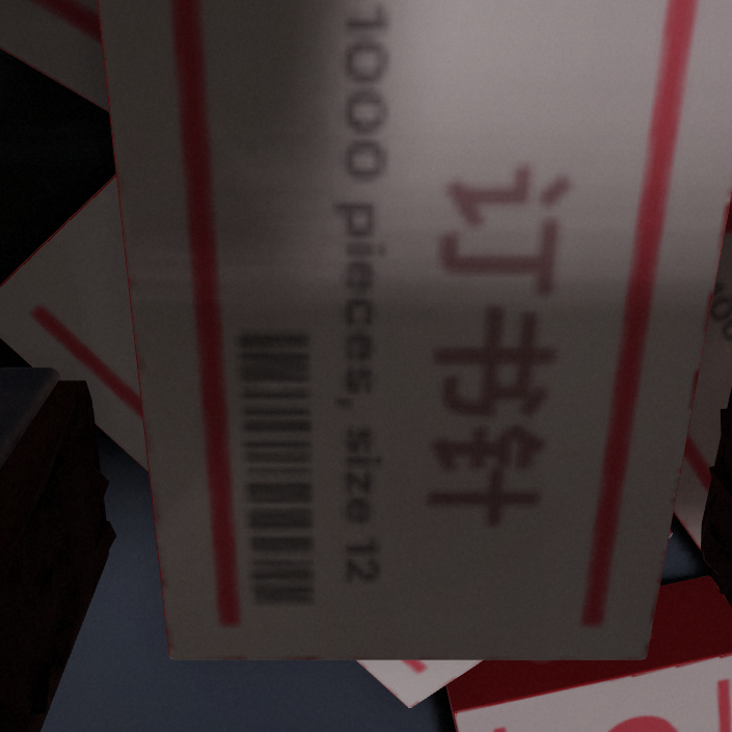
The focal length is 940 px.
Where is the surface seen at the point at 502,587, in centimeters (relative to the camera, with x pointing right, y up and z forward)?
(1.0, -1.7, 7.1)

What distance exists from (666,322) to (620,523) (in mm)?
16

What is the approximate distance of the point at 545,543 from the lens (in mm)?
69

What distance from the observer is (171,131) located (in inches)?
2.23

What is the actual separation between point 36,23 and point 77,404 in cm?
2.8

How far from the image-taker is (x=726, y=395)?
98mm

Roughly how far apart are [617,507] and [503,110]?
0.030m

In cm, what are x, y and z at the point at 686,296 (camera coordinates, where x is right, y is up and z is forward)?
(2.1, 0.4, 6.1)

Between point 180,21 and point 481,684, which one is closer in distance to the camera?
point 180,21

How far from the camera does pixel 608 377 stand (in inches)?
2.51

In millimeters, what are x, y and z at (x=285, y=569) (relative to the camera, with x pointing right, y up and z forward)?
(-6, -15, 70)

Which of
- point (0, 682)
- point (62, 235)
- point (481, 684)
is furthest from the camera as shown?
point (481, 684)

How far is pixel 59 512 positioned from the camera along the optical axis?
6.6 cm

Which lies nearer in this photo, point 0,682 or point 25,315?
point 0,682

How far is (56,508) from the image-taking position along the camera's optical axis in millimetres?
65

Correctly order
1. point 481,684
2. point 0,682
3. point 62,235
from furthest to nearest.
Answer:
point 481,684, point 62,235, point 0,682

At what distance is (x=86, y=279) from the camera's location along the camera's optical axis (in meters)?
0.091

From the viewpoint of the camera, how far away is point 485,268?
2.38 inches

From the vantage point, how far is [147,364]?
63 mm

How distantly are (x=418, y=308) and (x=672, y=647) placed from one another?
2.94 inches

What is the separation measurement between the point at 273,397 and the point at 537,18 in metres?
0.029

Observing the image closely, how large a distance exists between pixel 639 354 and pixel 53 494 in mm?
41
